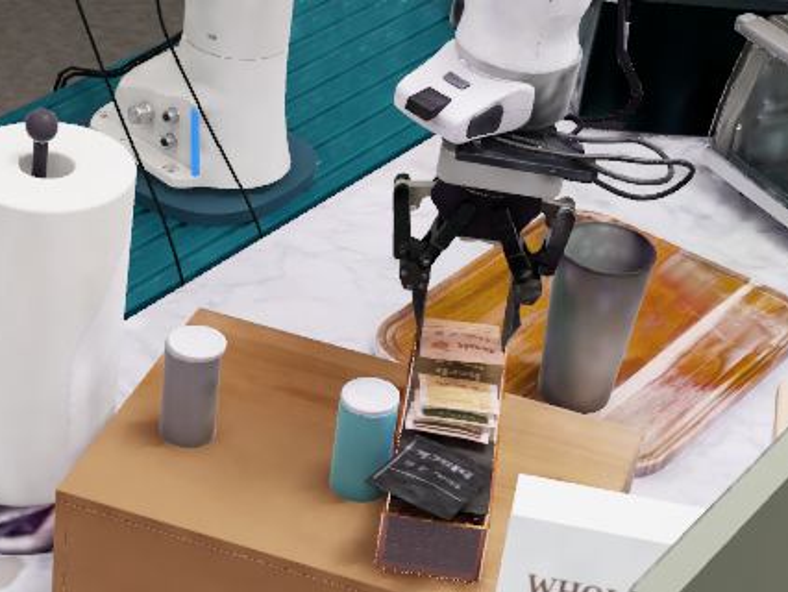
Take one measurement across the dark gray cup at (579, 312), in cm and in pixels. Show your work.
True size ~ 7.8 cm
Edges: (549, 302), (632, 330)
Size in pixels = sqrt((632 - 549)**2 + (330 - 302)**2) = 88 px
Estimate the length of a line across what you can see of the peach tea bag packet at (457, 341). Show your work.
True size ~ 6.3 cm
Edges: (421, 337), (501, 346)
Size in pixels = sqrt((501 - 421)**2 + (346 - 337)**2) = 81 px
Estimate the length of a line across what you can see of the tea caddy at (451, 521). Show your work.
True size ~ 7.7 cm
Edges: (383, 512), (489, 527)
Size in pixels = sqrt((489 - 383)**2 + (527 - 512)**2) = 107 px
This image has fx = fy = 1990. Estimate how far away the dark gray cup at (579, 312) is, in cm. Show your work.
Depth = focal length * true size / size in pixels = 1990 * 7.8 / 88 = 176.4 cm
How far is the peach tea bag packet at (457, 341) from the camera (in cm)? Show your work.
Depth = focal length * true size / size in pixels = 1990 * 6.3 / 81 = 154.8 cm
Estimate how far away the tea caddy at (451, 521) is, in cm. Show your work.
Depth = focal length * true size / size in pixels = 1990 * 7.7 / 107 = 143.2 cm
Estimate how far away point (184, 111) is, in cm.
207.2
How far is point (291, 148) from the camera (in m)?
2.21
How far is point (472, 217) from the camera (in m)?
1.49
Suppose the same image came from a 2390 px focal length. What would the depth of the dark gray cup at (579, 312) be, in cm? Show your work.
Depth = focal length * true size / size in pixels = 2390 * 7.8 / 88 = 211.8 cm
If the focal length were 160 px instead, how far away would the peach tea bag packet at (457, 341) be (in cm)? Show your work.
Depth = focal length * true size / size in pixels = 160 * 6.3 / 81 = 12.4 cm
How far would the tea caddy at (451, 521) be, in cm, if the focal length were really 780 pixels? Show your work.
Depth = focal length * true size / size in pixels = 780 * 7.7 / 107 = 56.1 cm
